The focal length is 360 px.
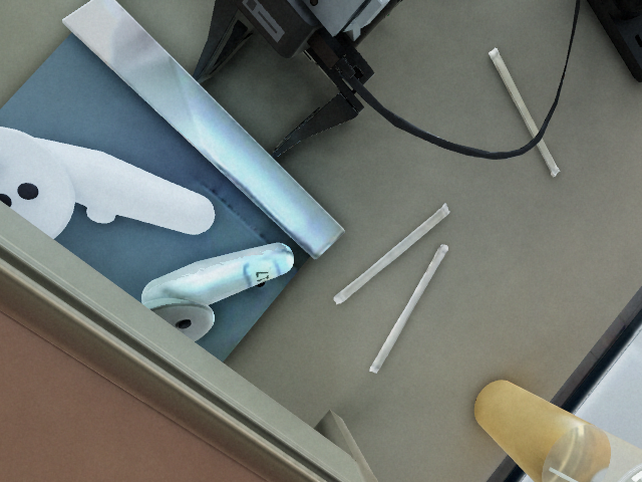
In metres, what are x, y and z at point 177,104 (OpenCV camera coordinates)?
(-0.106, -0.101, 0.266)

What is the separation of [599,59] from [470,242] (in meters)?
0.241

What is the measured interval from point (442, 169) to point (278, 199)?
16.9 centimetres

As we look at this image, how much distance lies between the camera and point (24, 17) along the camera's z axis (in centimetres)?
26.0

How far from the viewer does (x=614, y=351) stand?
142.9 cm

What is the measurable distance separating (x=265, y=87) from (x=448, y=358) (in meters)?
0.323

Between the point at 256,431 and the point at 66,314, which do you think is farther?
the point at 256,431

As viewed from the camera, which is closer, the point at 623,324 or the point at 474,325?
the point at 474,325

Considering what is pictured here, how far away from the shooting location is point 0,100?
263 mm

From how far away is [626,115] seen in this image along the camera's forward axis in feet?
1.288

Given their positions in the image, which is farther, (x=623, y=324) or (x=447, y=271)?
(x=623, y=324)

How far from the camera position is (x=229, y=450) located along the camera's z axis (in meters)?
0.189

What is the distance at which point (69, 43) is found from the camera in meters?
0.258

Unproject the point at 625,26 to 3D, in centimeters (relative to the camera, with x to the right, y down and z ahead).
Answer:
(31.4, -22.1, 36.2)

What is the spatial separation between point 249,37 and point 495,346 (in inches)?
15.36

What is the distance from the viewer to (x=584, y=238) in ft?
1.313

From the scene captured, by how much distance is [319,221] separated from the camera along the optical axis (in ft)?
0.994
